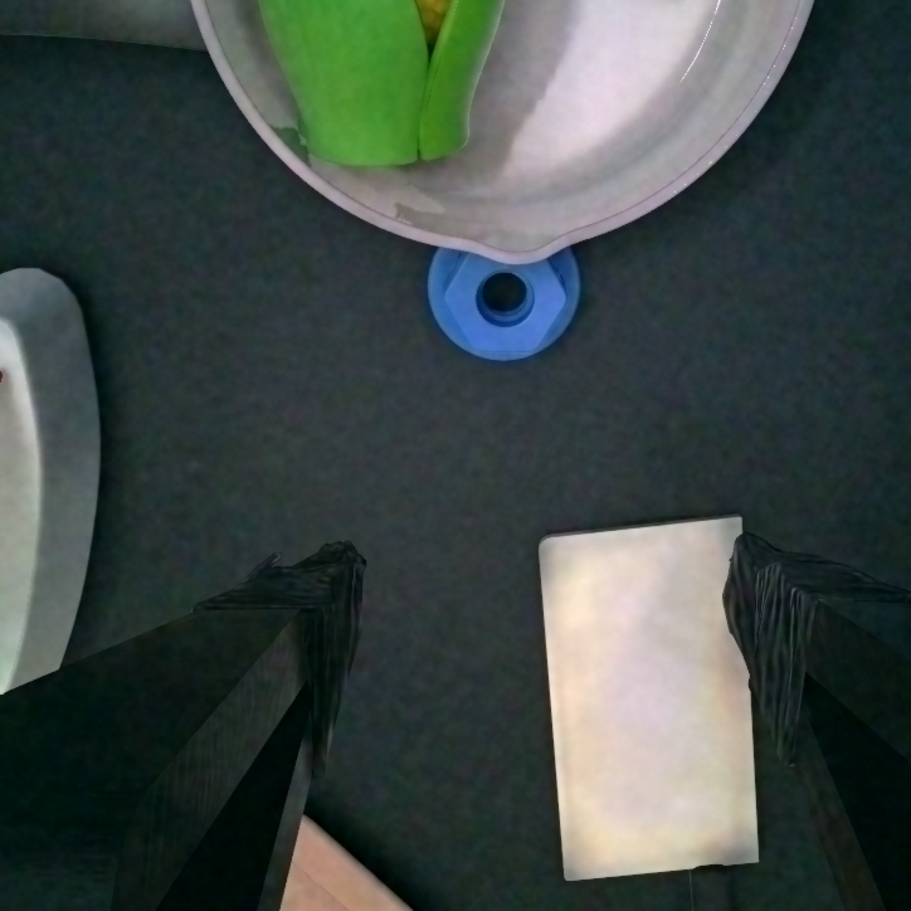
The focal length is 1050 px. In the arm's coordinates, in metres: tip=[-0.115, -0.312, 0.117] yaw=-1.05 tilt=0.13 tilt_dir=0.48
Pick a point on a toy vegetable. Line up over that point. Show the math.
Toy vegetable: at (321, 1)
Going straight down, the gripper lands at: (518, 353)
Gap right in the picture ~ -0.036 m
Gap up in the picture ~ 0.075 m
Picture right, in the arm's axes = (cos(yaw), sin(yaw)) = (cos(-1.05), sin(-1.05)) = (0.498, -0.867)
Picture up, in the arm's axes = (-sin(yaw), cos(yaw)) = (0.867, 0.498)
Move = gap right * picture right + gap up * picture up = -0.036 * (0.498, -0.867) + 0.075 * (0.867, 0.498) = (0.047, 0.069) m
Goal = tip + move = (-0.115, -0.312) + (0.047, 0.069) = (-0.068, -0.243) m
Length of the move = sqrt(0.047**2 + 0.069**2) = 0.083 m
Lined up to begin with (within 0.02 m)? 0.083 >= 0.02, so no
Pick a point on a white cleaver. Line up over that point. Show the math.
White cleaver: at (641, 799)
Going straight down, the gripper lands at: (518, 353)
Gap right in the picture ~ 0.036 m
Gap up in the picture ~ -0.124 m
Picture right, in the arm's axes = (cos(yaw), sin(yaw)) = (cos(-1.05), sin(-1.05)) = (0.498, -0.867)
Picture up, in the arm's axes = (-sin(yaw), cos(yaw)) = (0.867, 0.498)
Move = gap right * picture right + gap up * picture up = 0.036 * (0.498, -0.867) + (-0.124) * (0.867, 0.498) = (-0.090, -0.093) m
Goal = tip + move = (-0.115, -0.312) + (-0.090, -0.093) = (-0.205, -0.405) m
Length of the move = sqrt((-0.090)**2 + (-0.093)**2) = 0.129 m
Lined up to begin with (within 0.02 m)? 0.129 >= 0.02, so no
